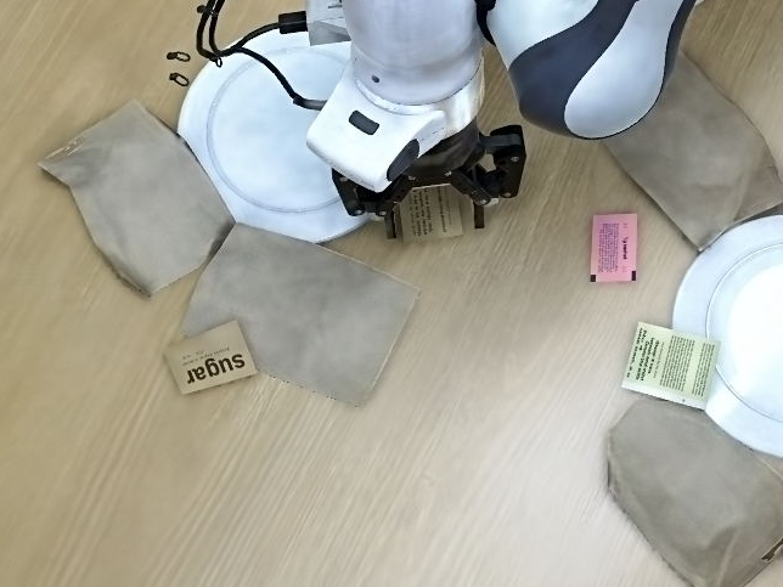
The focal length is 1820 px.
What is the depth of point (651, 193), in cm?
139.7
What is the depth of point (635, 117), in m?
1.12
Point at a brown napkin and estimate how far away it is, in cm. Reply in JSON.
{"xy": [348, 326], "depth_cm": 138.5}
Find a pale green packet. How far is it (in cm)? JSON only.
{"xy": [666, 350], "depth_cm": 135.3}
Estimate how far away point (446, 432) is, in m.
1.35
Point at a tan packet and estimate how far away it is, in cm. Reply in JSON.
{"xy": [227, 348], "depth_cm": 138.3}
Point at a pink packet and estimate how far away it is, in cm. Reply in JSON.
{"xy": [618, 235], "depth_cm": 139.0}
